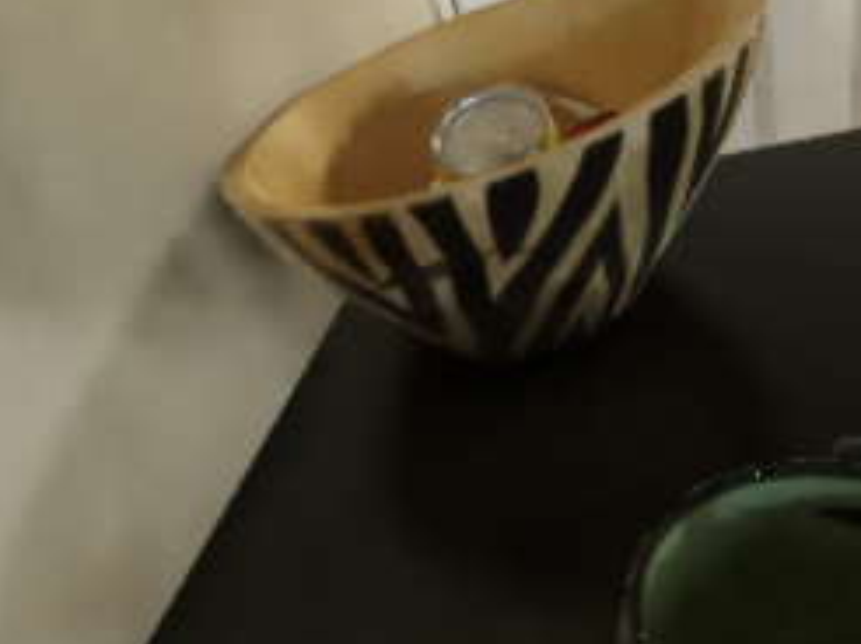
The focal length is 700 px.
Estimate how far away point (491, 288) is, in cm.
34.1
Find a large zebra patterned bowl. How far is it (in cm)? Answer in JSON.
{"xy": [621, 47], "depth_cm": 46.5}
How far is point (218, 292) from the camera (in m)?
0.43
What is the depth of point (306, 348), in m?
0.52
